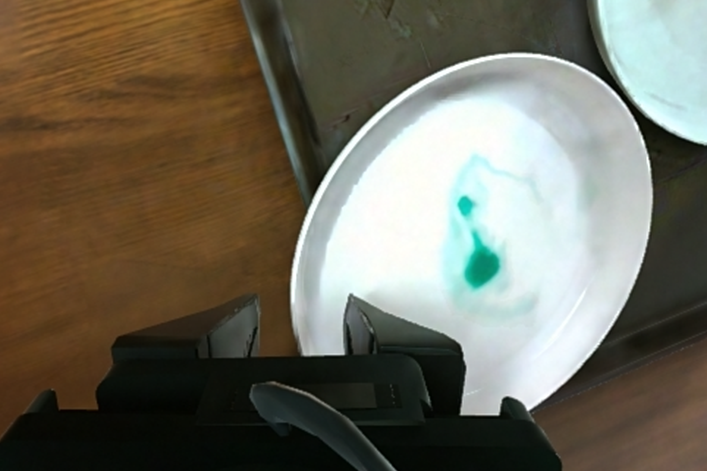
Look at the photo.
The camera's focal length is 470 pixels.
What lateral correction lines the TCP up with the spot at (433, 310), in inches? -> 2.5 in right
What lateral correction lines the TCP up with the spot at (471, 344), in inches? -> 3.4 in right
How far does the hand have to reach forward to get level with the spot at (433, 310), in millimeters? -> 39 mm
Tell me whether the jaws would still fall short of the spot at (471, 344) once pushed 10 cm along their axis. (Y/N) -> N
